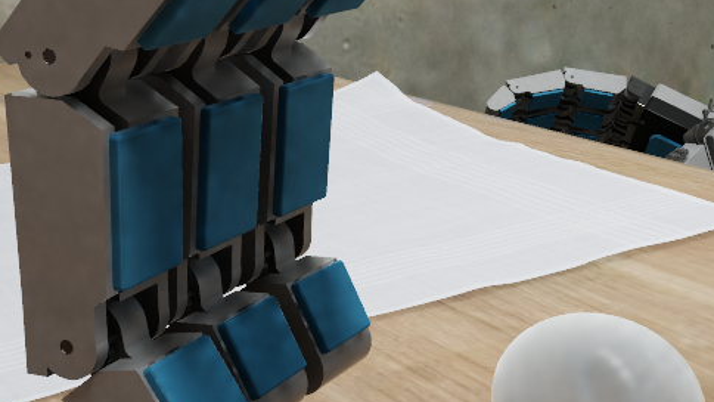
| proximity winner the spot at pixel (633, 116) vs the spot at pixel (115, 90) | the spot at pixel (115, 90) |
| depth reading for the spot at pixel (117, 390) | 28.0 cm |
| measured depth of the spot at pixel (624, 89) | 131.7 cm |
